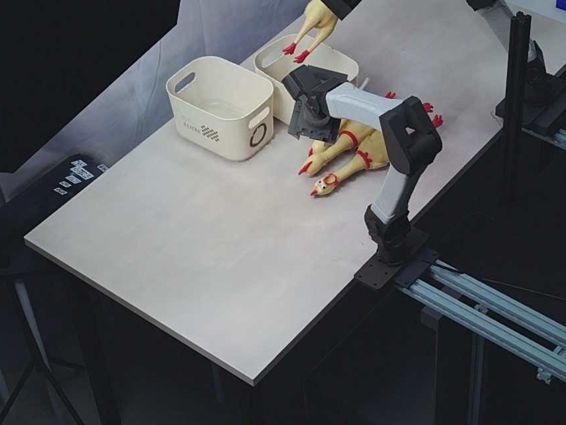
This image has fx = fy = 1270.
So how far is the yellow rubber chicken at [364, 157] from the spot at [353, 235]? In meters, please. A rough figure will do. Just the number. 0.2
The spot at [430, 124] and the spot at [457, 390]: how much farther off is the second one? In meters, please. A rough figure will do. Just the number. 0.5
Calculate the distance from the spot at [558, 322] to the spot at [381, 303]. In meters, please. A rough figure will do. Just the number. 0.8
